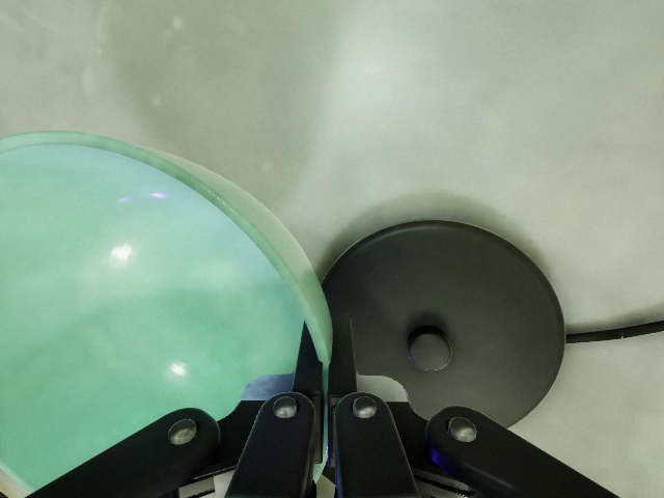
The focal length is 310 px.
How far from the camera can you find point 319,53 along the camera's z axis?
19.1 cm

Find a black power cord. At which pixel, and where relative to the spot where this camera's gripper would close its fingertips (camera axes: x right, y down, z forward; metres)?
(589, 338), offset (0.161, 0.020, 0.081)

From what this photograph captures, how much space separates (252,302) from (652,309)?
0.769 ft

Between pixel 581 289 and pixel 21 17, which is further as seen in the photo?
pixel 21 17

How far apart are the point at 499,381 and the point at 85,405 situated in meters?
0.228

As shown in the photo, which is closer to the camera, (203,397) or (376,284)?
(203,397)

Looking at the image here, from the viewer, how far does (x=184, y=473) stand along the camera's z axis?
52 mm

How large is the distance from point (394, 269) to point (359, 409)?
0.139 m

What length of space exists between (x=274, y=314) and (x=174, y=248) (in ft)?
0.198

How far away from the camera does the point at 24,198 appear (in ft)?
0.360

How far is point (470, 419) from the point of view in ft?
0.197

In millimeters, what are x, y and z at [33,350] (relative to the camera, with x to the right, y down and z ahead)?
(-132, 45, 137)

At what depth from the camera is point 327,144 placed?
0.202 meters

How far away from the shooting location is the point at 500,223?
0.629ft

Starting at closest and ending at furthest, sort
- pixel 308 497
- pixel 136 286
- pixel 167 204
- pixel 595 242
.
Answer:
pixel 308 497 < pixel 167 204 < pixel 136 286 < pixel 595 242

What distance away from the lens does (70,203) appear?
0.404ft

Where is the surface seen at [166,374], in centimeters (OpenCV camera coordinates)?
(-8.8, 6.7, 16.5)

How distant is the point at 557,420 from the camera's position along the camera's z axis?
21.2 centimetres
